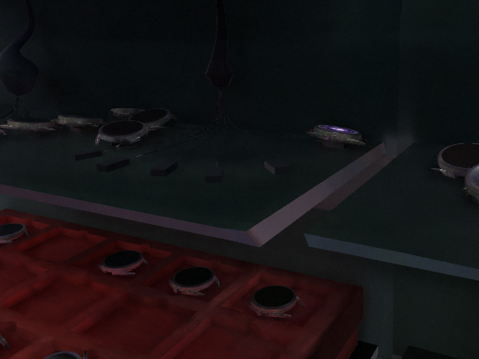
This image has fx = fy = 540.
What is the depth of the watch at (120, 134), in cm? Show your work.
True size ≈ 4.5 cm
Endpoints: (98, 134), (146, 134)
Size in the image = 146 - 98 = 48 px
Distance = focal length · true size / size in the image = 540 · 4.5 / 48 = 50.6 cm
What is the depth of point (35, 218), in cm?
76.8
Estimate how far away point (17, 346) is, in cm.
49.8
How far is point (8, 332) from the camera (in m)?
0.519
